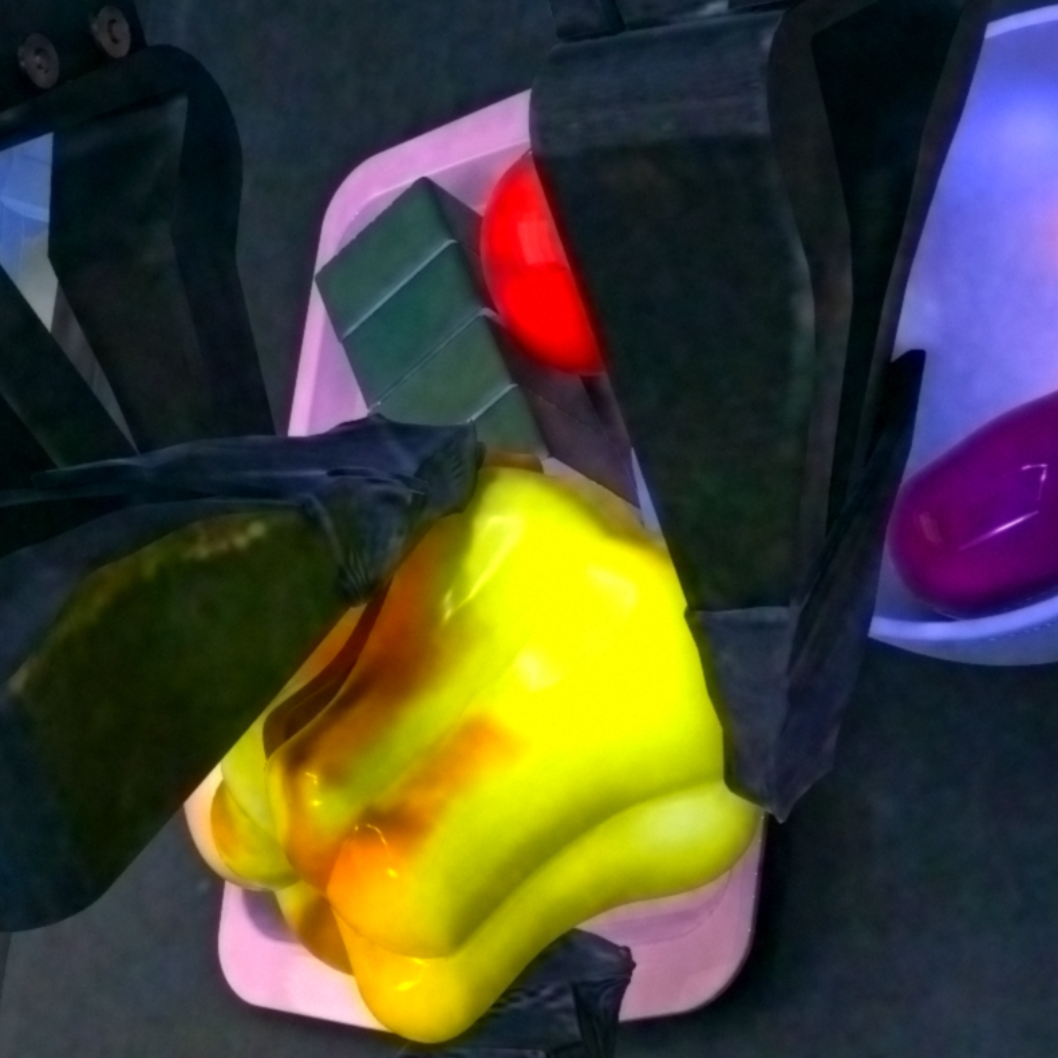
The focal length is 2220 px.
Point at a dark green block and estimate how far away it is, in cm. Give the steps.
Location: (431, 210)
Opposite edges: (321, 298), (467, 206)
Apparent span = sqrt((467 - 321)^2 + (298 - 206)^2) = 173 px
Actual span: about 4.0 cm
Depth = focal length * actual span / apparent span = 2220 * 4.0 / 173 = 51.3 cm
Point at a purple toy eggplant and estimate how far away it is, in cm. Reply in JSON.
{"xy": [1053, 481], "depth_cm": 39.1}
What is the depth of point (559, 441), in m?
0.472
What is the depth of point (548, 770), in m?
0.211
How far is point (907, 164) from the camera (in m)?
0.191
